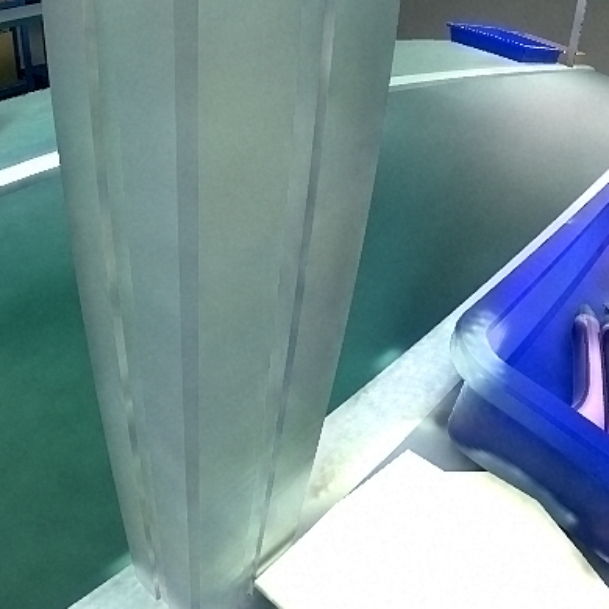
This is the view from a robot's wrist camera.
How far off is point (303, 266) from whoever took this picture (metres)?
0.104 m.
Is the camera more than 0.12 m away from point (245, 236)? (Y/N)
N.
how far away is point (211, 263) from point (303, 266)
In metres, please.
0.027 m.
